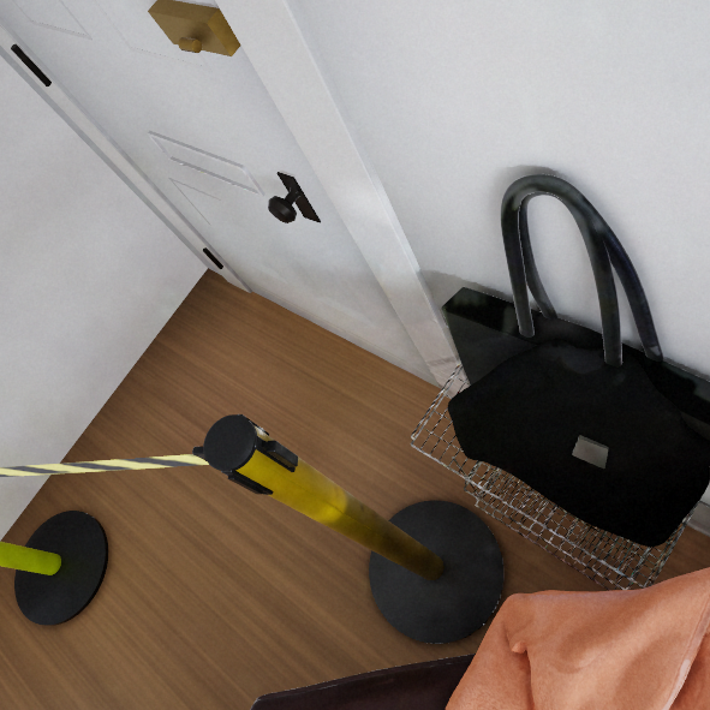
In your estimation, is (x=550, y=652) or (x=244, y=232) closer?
(x=550, y=652)

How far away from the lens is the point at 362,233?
3.579 feet

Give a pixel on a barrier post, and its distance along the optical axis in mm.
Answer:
(413, 560), 1327 mm

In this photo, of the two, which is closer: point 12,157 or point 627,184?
point 627,184

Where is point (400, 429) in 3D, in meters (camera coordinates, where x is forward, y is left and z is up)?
(1.789, -0.128, -0.210)

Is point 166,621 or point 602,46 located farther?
point 166,621

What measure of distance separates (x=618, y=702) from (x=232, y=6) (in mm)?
839

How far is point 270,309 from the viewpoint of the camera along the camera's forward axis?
213.4 centimetres

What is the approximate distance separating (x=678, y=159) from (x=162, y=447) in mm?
1798

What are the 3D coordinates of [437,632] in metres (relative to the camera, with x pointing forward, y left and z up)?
(1.509, -0.196, -0.658)

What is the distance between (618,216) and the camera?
67.2 centimetres

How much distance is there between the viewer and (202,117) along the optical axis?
43.53 inches

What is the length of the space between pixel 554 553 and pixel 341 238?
0.86 m

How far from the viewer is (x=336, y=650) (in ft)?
5.22

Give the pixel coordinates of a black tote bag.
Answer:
(494,335)

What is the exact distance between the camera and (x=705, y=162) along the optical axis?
1.773 feet

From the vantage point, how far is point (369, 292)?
1.42 m

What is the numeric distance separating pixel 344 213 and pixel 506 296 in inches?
11.79

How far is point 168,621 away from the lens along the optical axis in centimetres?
177.5
